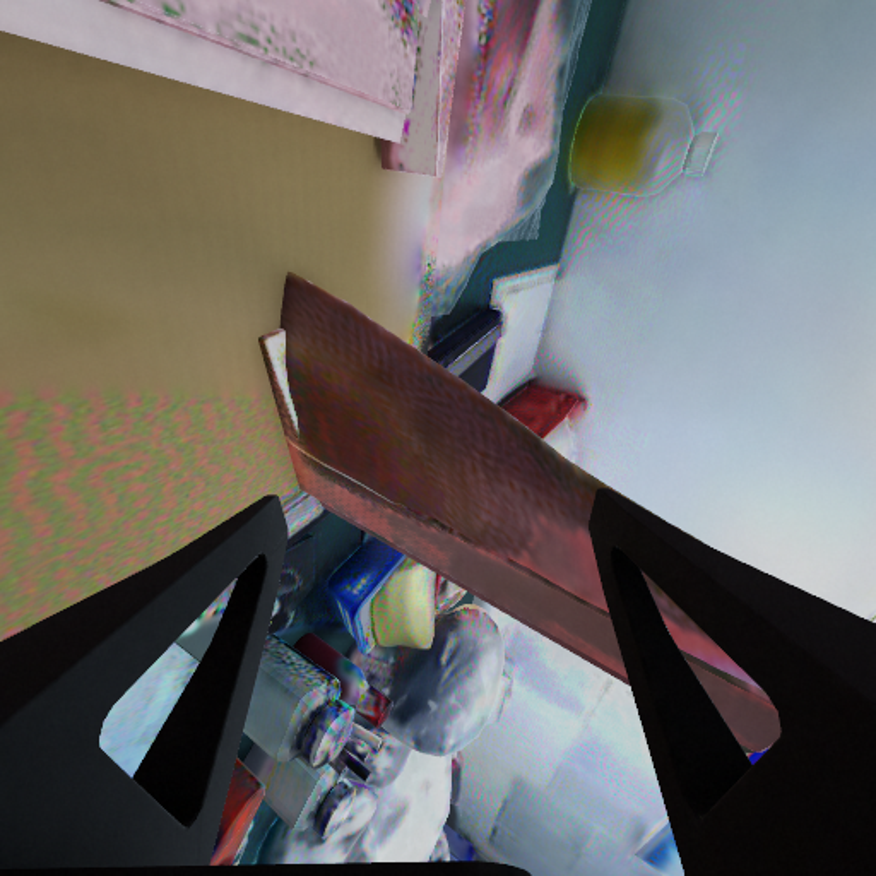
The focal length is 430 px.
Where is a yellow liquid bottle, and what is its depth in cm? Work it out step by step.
Location: (640, 144)
Opposite edges: (574, 136), (711, 154)
Span in pixels = √((711 - 574)² + (154 - 136)²) = 138 px
Real span ≈ 20.7 cm
Distance = focal length × real span / span in pixels = 430 × 20.7 / 138 = 64.5 cm
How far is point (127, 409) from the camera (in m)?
0.18
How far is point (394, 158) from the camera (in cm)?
24.4
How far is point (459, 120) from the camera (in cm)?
36.7
